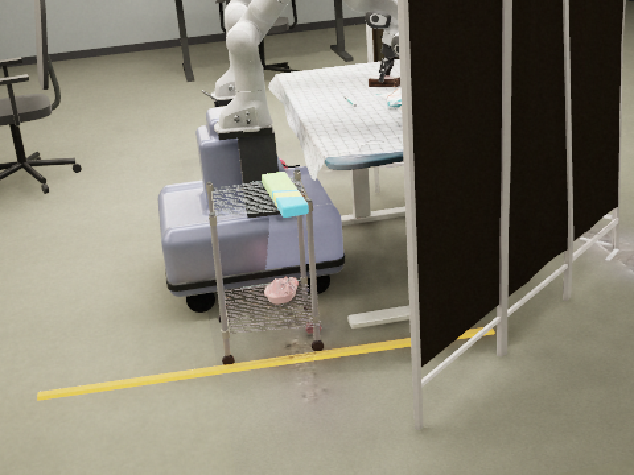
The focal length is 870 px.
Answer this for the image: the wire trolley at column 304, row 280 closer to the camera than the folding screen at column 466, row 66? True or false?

False.

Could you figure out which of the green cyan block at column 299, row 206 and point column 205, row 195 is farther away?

point column 205, row 195

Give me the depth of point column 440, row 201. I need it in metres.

2.54

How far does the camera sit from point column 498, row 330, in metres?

3.03

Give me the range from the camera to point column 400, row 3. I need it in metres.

2.20

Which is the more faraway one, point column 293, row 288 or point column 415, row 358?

point column 293, row 288

